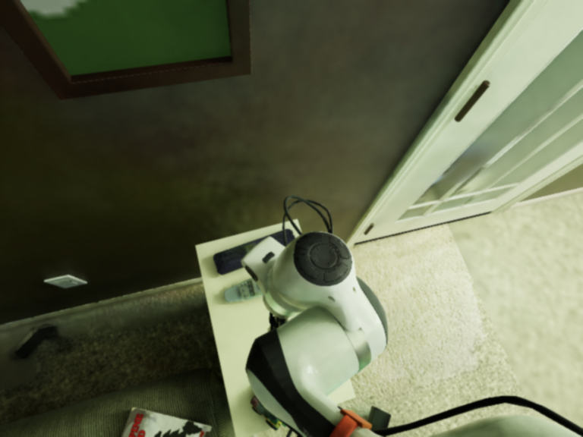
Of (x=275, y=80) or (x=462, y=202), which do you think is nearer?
(x=275, y=80)

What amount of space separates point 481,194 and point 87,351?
5.692 feet

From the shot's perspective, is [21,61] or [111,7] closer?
[111,7]

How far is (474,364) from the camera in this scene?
1.481 metres

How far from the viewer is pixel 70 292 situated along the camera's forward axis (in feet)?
3.928

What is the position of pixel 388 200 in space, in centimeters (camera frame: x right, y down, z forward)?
(32.9, -6.1, 115.4)

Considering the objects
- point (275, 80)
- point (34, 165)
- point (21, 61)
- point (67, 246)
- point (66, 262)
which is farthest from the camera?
point (66, 262)

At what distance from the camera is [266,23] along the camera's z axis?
0.432 m

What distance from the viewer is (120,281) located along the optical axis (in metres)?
1.224

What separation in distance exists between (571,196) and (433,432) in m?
1.465

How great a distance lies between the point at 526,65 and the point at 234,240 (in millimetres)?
699

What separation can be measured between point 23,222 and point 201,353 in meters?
0.910

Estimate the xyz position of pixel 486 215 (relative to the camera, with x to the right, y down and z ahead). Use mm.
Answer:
(1021, -18, 1774)

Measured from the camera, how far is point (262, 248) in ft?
1.751

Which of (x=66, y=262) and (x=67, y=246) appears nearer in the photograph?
(x=67, y=246)

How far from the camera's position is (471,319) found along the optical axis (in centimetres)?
155.3

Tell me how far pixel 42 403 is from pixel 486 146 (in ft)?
5.851

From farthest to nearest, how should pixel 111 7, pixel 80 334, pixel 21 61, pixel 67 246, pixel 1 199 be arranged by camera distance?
1. pixel 80 334
2. pixel 67 246
3. pixel 1 199
4. pixel 21 61
5. pixel 111 7

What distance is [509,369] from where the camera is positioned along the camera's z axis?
1.487 m

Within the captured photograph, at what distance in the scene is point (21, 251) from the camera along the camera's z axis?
2.701 feet

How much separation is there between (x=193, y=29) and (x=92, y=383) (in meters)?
1.444

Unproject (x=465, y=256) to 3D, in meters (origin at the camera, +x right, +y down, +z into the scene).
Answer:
(0.859, 0.189, 1.675)

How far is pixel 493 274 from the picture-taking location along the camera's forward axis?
165.3 centimetres
